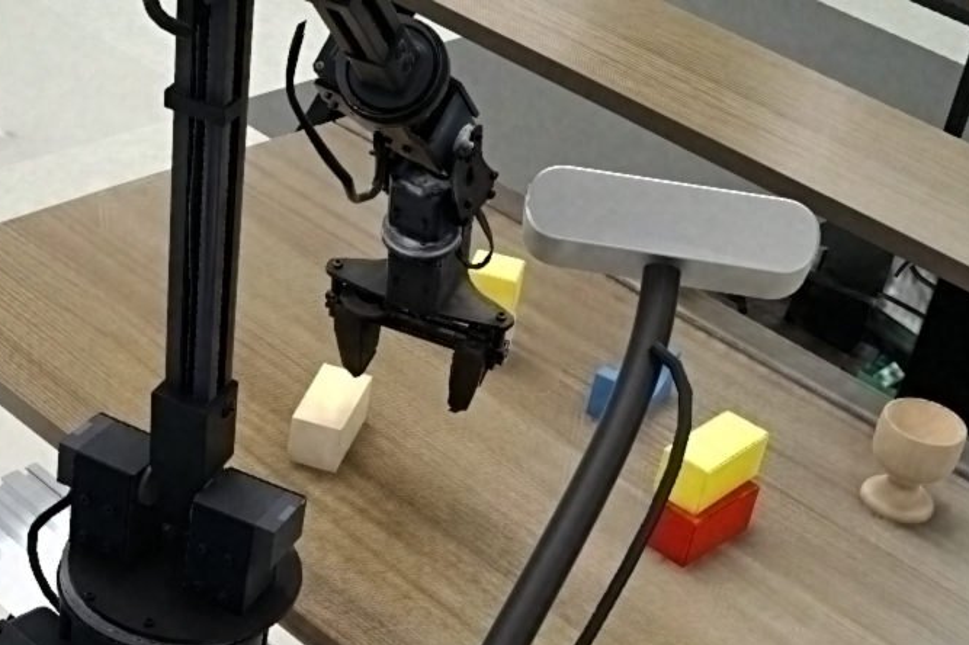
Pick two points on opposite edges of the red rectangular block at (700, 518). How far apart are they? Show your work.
Physical span ≈ 6.8 cm
Edges: (652, 548), (756, 485)
Span in the image = √((756 − 652)² + (548 − 485)²) = 122 px
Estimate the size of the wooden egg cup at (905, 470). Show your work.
Physical span ≈ 7.1 cm
Edges: (887, 518), (933, 402)
Span in the image = √((933 − 887)² + (518 − 402)²) = 125 px
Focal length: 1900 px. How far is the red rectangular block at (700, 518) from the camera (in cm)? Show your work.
Depth = focal length × physical span ÷ span in the image = 1900 × 6.8 ÷ 122 = 105.9 cm
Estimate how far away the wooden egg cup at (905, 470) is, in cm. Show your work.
Depth = focal length × physical span ÷ span in the image = 1900 × 7.1 ÷ 125 = 107.9 cm
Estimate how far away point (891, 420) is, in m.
1.088
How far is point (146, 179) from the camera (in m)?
1.302
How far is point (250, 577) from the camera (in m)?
0.772
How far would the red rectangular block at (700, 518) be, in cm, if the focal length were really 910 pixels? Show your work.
Depth = focal length × physical span ÷ span in the image = 910 × 6.8 ÷ 122 = 50.7 cm
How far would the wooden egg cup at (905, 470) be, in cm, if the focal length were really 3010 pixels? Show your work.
Depth = focal length × physical span ÷ span in the image = 3010 × 7.1 ÷ 125 = 171.0 cm
